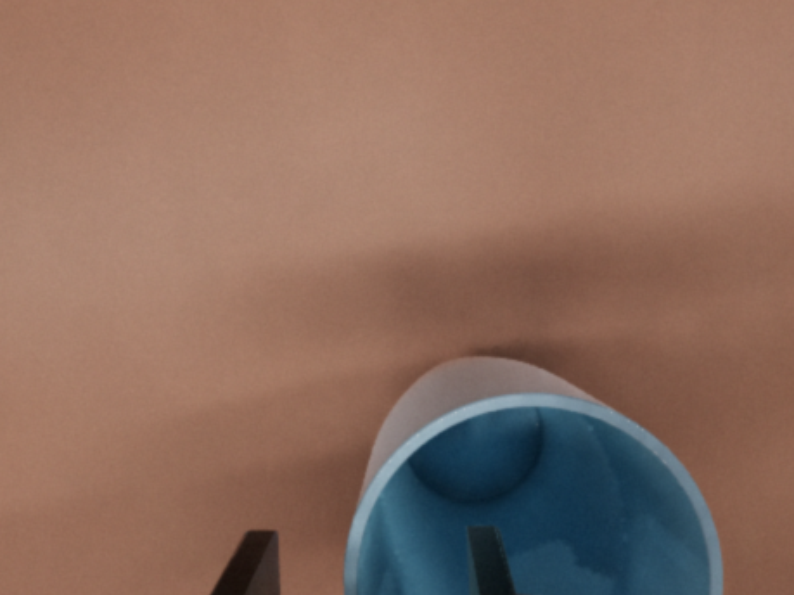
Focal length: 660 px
Which way, up or down in its own camera frame, should the end effector shift to point directly at the spot at pixel <175, 215>? Answer: up
remaining fingertip advance to the spot at pixel <327, 531>? (Unit: mm) Number only. Answer: 88
Tell me the distance from the viewpoint to the spot at pixel <782, 445>. (Unit: mm) Number only. Answer: 242
Does reaching the spot at pixel <175, 215> mean moving the hand left or right? Answer: left
